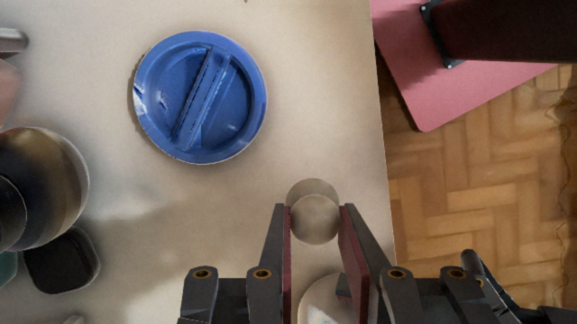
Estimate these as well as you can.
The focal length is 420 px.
L/R offset from the jaws to the slender tube at pixel <10, 41> ... 18 cm left
